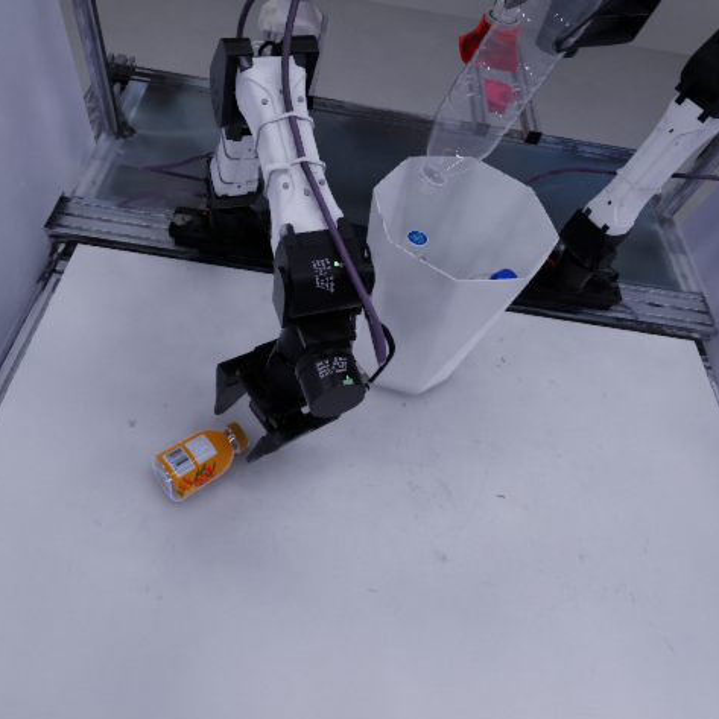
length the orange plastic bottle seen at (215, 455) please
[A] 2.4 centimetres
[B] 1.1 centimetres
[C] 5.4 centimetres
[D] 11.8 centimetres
D

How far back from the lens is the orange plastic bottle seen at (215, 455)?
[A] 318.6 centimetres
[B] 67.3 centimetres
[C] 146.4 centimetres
B

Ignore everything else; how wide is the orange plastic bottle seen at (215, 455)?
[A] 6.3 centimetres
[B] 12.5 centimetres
A

